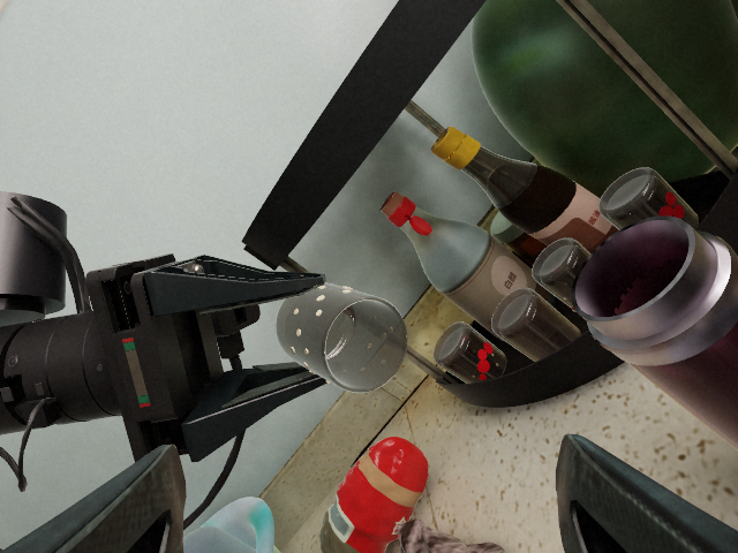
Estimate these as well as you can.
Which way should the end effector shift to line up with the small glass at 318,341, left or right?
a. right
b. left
b.
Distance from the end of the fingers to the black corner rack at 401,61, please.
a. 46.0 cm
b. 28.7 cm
b.
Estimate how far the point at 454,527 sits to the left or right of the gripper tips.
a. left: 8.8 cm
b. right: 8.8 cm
b.
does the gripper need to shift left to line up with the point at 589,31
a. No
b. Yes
a.
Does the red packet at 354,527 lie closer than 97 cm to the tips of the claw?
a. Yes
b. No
a.
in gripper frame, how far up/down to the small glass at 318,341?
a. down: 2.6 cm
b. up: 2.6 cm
a.
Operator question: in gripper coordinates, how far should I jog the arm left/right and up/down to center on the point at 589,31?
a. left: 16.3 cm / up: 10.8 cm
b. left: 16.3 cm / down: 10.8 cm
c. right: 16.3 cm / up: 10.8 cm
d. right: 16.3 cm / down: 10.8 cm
c.
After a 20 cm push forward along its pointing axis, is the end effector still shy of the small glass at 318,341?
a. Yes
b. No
b.
